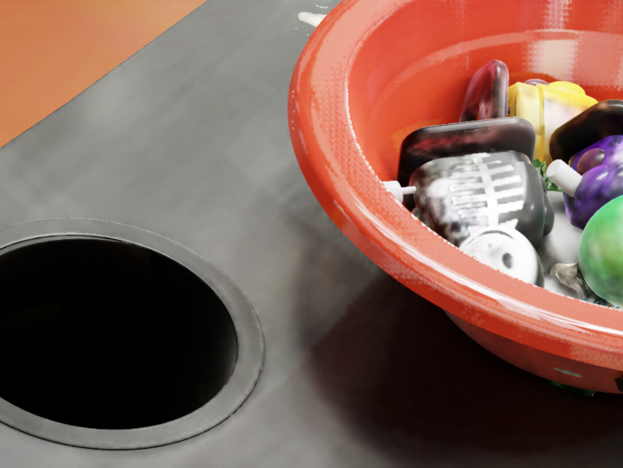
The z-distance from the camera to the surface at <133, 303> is 29 inches.
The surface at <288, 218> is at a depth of 29 inches.
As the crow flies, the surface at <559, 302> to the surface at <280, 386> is 3 inches.
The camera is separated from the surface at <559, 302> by 26 inches.
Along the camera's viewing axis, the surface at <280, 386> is 27 inches out.
